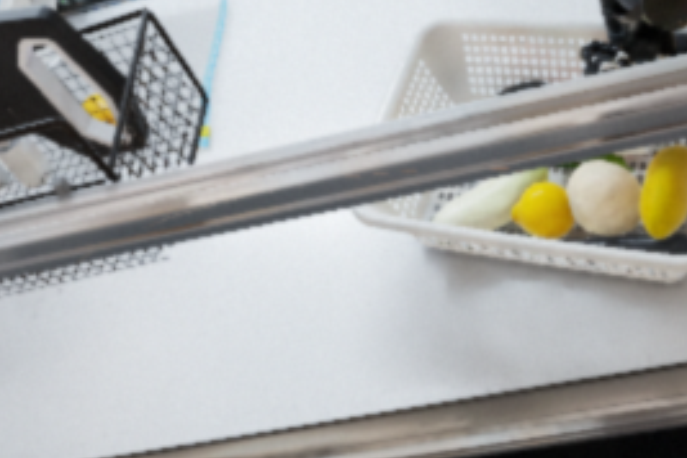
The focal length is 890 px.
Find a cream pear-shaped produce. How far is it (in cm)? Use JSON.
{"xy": [595, 186], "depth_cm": 81.2}
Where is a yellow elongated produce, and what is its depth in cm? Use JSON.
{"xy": [659, 201], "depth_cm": 78.4}
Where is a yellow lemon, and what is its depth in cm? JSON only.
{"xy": [539, 207], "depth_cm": 84.0}
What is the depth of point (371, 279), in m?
0.918
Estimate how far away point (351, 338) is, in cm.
88.5
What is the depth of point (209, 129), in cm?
109.6
